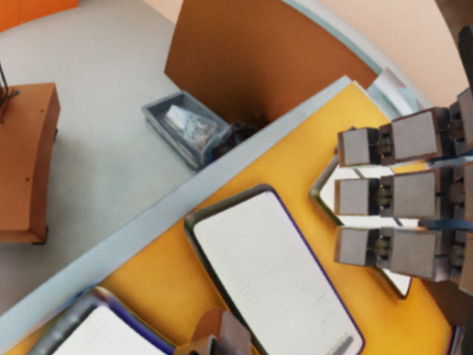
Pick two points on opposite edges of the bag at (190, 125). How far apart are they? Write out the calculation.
Actual size ≈ 23.3 cm
Edges: (168, 111), (208, 137)
Apparent size = √((208 − 168)² + (137 − 111)²) = 48 px
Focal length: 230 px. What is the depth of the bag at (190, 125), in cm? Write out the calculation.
Depth = focal length × actual size ÷ apparent size = 230 × 23.3 ÷ 48 = 111.6 cm
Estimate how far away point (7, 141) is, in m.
0.532
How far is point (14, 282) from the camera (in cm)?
53.8
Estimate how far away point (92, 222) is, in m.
0.831
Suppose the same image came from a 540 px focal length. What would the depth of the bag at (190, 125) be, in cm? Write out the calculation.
Depth = focal length × actual size ÷ apparent size = 540 × 23.3 ÷ 48 = 262.1 cm
